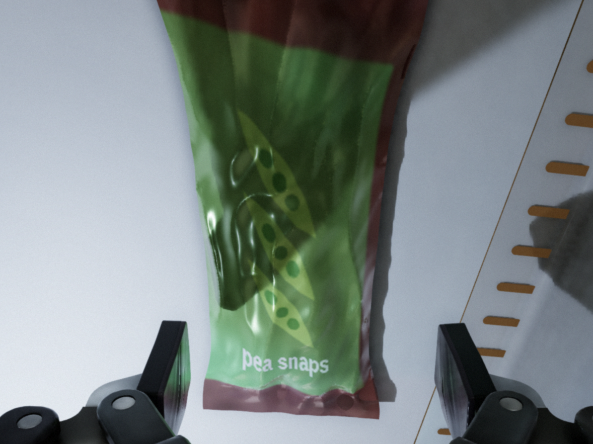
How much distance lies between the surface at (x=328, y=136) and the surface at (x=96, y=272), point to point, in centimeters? 9.3 cm.
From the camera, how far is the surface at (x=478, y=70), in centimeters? 17.1 cm.
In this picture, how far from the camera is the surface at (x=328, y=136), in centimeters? 16.5 cm.
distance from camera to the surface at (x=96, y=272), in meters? 0.210 m.
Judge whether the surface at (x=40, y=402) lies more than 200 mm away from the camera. Yes.
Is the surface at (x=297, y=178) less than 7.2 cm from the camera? No.
